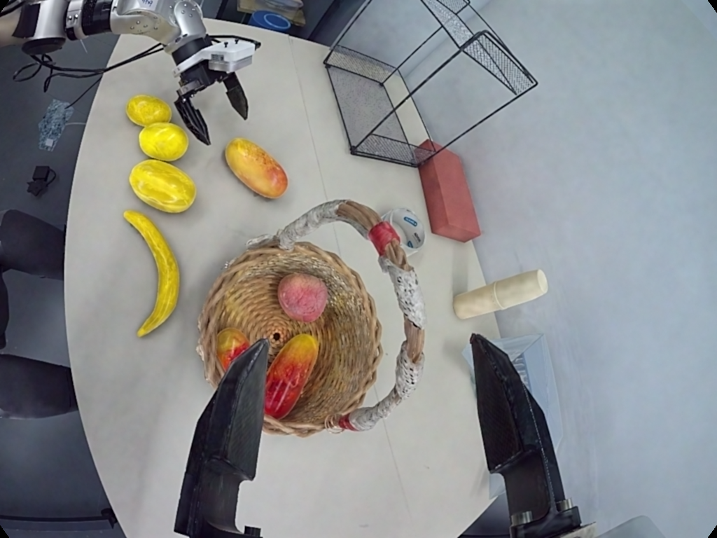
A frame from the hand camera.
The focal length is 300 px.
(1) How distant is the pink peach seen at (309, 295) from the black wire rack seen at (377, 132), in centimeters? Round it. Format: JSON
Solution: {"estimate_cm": 46}
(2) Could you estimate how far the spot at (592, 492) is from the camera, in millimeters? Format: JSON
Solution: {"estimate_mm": 459}
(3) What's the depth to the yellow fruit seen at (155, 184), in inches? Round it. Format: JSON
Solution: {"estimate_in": 12}
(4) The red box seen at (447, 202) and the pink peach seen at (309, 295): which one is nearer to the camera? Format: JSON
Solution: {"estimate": "pink peach"}
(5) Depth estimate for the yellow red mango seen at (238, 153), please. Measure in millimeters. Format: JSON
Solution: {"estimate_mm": 381}
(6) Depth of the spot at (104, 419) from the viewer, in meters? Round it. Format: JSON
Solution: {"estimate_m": 0.22}
